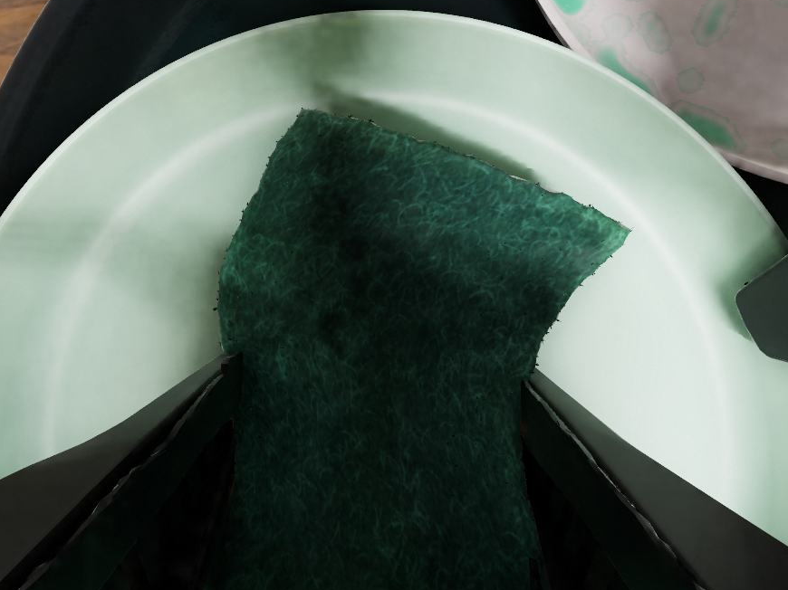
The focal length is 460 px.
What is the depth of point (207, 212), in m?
0.117
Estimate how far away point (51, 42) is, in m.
0.114
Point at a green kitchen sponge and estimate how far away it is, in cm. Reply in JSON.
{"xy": [381, 478], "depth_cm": 7.9}
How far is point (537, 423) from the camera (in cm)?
7.3
